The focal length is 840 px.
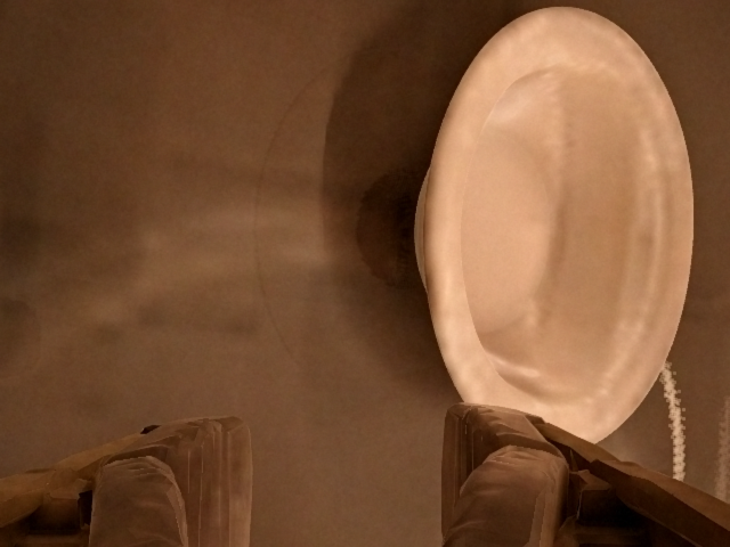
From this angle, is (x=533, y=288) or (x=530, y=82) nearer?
(x=530, y=82)

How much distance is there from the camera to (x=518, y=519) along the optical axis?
71 mm

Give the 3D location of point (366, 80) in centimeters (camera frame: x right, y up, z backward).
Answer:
(0.1, 6.4, -27.5)

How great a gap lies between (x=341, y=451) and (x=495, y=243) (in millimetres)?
101

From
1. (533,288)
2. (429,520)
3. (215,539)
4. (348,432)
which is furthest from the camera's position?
(533,288)

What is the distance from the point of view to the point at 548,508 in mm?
78

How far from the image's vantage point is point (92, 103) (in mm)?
215

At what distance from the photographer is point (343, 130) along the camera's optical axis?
0.27m

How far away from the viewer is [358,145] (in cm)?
27.4

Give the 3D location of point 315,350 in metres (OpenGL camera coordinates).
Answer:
(-0.016, -0.025, -0.267)

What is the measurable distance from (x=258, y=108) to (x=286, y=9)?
3.2cm

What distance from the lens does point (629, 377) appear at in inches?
12.17

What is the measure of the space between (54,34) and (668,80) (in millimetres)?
297

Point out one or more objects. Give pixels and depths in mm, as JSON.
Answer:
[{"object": "white bowl", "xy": [607, 233], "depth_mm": 336}]

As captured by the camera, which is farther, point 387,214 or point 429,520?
point 429,520

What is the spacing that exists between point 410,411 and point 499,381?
4.8cm

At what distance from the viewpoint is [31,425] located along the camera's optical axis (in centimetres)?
20.9

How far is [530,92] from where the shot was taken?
301 mm
